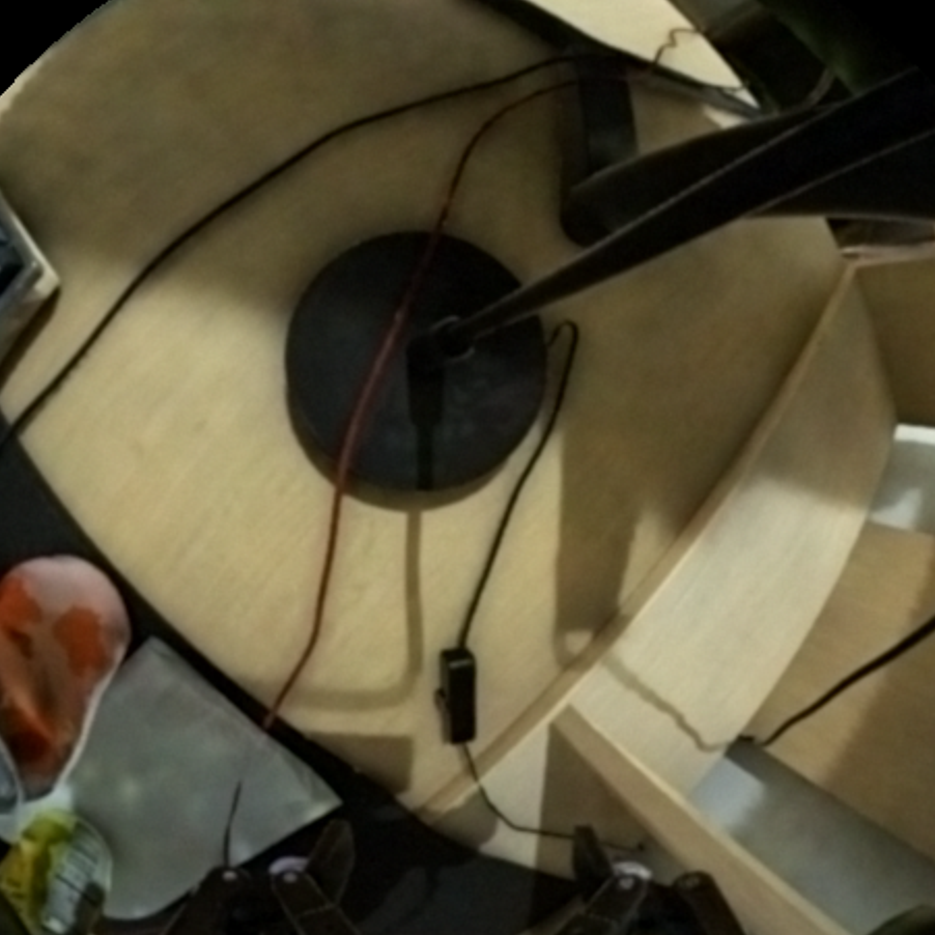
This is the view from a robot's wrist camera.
Fingertips: closer than 3.9 centimetres to the lamp cord switch at [457, 681]?
=> No.
Shift needed to aim at point [224, 807], excluding any forward motion?
=> 14.3 centimetres to the left and 4.0 centimetres down, roughly.
Is point [585, 434] rightward of where the gripper currently is?
=> Yes.
Say whether point [784, 332] is less than 20 centimetres from the pincer tips.
=> No.
Along the approach axis, how far is point [585, 434] ahead of the jaws?
=> 7.0 centimetres in the pointing direction.
Is moving up or moving down in the wrist cam view what aims the gripper at point [585, 434]?
=> Shift up, then it points at point [585, 434].
